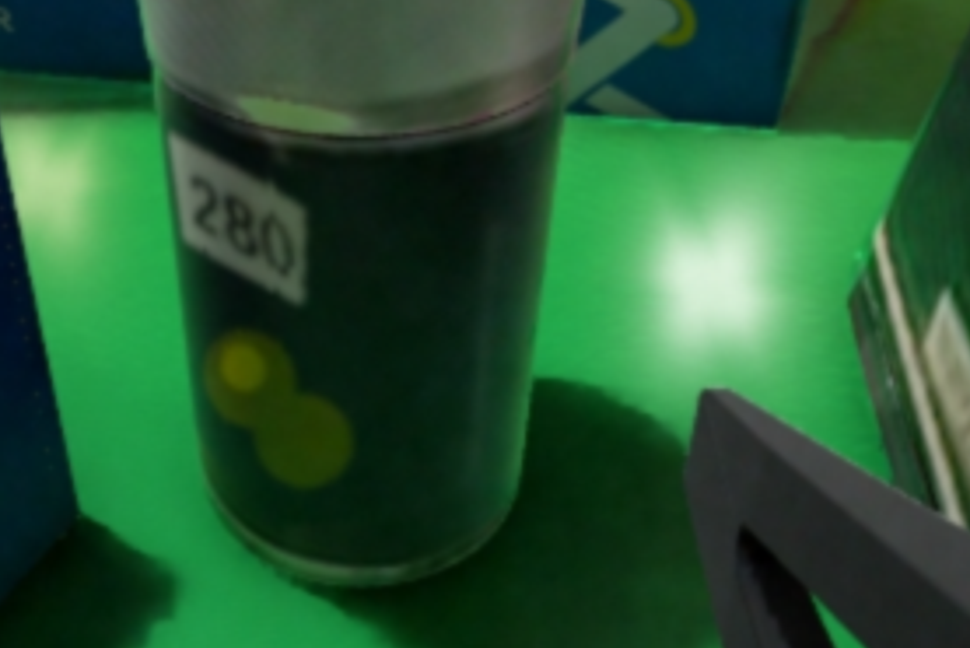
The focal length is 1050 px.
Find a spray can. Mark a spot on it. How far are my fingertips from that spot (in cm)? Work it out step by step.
Where the fingertips would meet: at (326, 441), depth ~ 11.5 cm
Spray can: at (285, 281), depth ~ 15.1 cm
Forward = object depth - fingertip depth = 15.1 - 11.5 = 3.6 cm
Right of the fingertips ~ -0.7 cm
Down from the fingertips ~ -1.4 cm
Distance = sqrt(forward**2 + right**2 + down**2) = sqrt(3.6**2 + (-0.7)**2 + (-1.4)**2) = 3.9 cm
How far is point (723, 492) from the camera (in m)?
0.10
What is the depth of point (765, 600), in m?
0.10
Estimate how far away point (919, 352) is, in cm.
20.3
